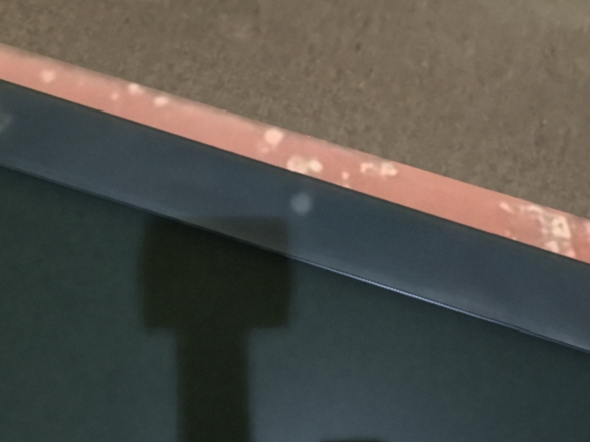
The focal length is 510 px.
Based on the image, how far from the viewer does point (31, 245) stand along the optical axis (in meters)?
0.164

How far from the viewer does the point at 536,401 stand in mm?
155

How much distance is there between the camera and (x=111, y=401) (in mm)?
151

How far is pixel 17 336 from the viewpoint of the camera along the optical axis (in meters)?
0.155

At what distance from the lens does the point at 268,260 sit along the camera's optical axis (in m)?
0.166

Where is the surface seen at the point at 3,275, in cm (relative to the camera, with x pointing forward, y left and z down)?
(16.1, 9.1, 1.8)

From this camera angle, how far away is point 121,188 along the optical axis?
16.6cm

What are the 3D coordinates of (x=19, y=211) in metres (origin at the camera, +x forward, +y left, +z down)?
(0.168, 0.089, -0.003)

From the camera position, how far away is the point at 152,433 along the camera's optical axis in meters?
0.148

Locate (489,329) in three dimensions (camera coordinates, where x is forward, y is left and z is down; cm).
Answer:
(16.2, -6.2, 3.5)

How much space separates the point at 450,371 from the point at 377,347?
24 millimetres

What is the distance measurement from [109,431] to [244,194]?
8.2cm

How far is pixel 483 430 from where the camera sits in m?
0.152

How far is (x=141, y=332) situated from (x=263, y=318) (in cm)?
3.8

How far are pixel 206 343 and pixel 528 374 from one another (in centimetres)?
10.1

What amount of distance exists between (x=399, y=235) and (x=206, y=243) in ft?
0.205

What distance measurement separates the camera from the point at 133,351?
155 millimetres

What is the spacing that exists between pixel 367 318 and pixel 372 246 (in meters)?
0.023
